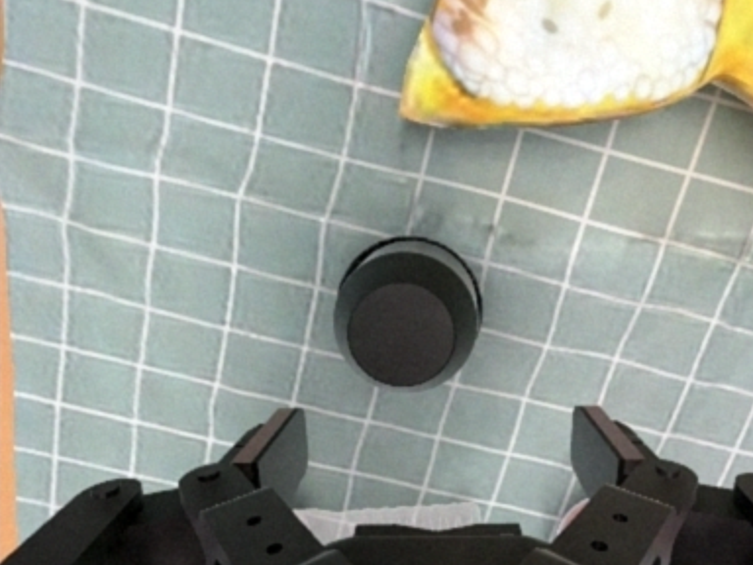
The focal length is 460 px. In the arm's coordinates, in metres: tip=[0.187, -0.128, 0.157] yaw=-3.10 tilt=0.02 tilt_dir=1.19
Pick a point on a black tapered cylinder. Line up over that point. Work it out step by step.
Black tapered cylinder: at (408, 348)
Going straight down, the gripper lands at: (440, 370)
Gap right in the picture ≈ -0.015 m
Gap up in the picture ≈ 0.011 m
Picture right, in the arm's axes = (cos(yaw), sin(yaw)) = (cos(-3.10), sin(-3.10)) = (-0.999, -0.042)
Picture up, in the arm's axes = (-sin(yaw), cos(yaw)) = (0.042, -0.999)
Move = gap right * picture right + gap up * picture up = -0.015 * (-0.999, -0.042) + 0.011 * (0.042, -0.999) = (0.015, -0.010) m
Target = tip + move = (0.187, -0.128) + (0.015, -0.010) = (0.202, -0.138) m
Distance to move = sqrt(0.015^2 + (-0.010)^2) = 0.018 m
Already lined up (within 0.02 m)? 0.018 < 0.02, so yes
